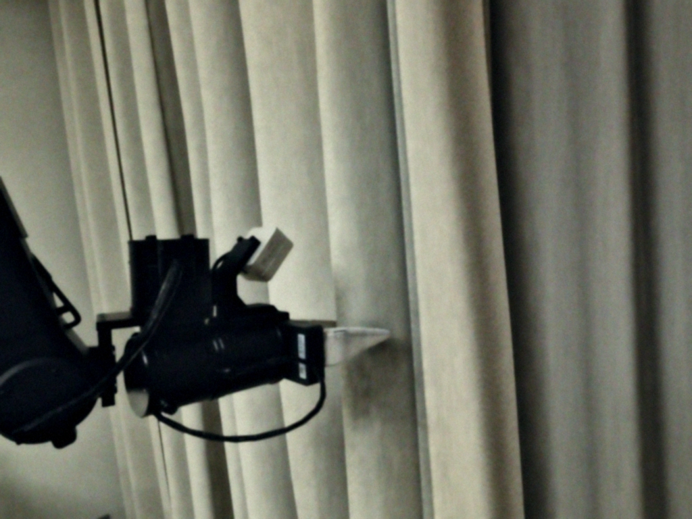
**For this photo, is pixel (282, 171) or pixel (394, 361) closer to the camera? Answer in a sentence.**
Pixel (394, 361) sits closer.

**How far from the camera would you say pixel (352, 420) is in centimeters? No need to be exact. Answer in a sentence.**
The camera is 45 cm from pixel (352, 420).

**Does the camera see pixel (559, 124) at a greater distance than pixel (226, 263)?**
Yes

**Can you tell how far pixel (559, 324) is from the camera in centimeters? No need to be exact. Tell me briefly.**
49 cm, roughly.

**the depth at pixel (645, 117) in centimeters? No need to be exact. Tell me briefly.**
Maybe 46 cm.

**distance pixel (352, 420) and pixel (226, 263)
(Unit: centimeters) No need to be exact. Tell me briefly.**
Somewhere around 21 cm.

